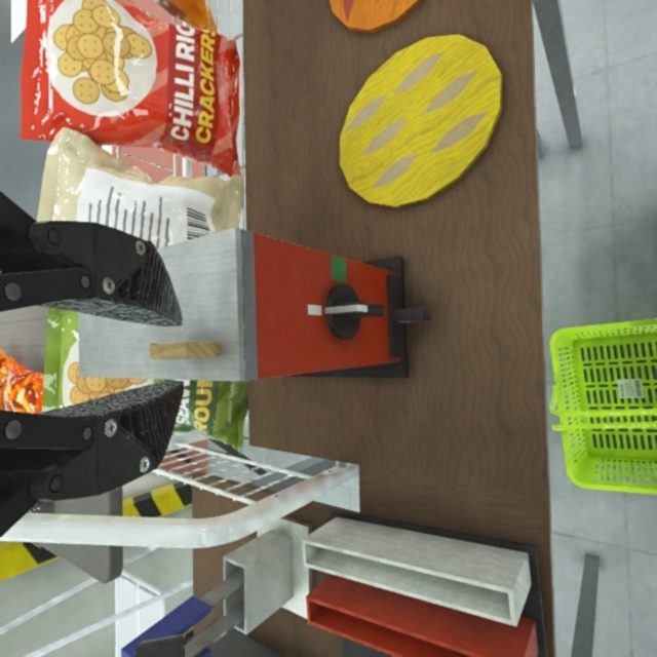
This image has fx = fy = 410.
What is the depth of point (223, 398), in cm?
45.6
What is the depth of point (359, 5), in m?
0.38
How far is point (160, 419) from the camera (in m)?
0.16
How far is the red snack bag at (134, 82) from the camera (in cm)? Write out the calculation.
Actual size ≈ 13.9 cm
Opposite edges: (123, 146), (147, 14)
Size in the image = √((147 - 123)² + (146 - 14)²) = 134 px
Distance = focal length · actual size / size in the image = 410 · 13.9 / 134 = 42.5 cm
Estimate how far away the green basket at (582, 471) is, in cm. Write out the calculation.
Actual size ≈ 34.8 cm
Opposite edges: (603, 324), (603, 489)
Size in the image = 489 - 324 = 165 px
Distance = focal length · actual size / size in the image = 410 · 34.8 / 165 = 86.5 cm
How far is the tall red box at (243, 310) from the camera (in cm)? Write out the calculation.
Actual size ≈ 7.6 cm
Opposite edges: (243, 229), (243, 380)
Size in the image = 380 - 229 = 151 px
Distance = focal length · actual size / size in the image = 410 · 7.6 / 151 = 20.6 cm
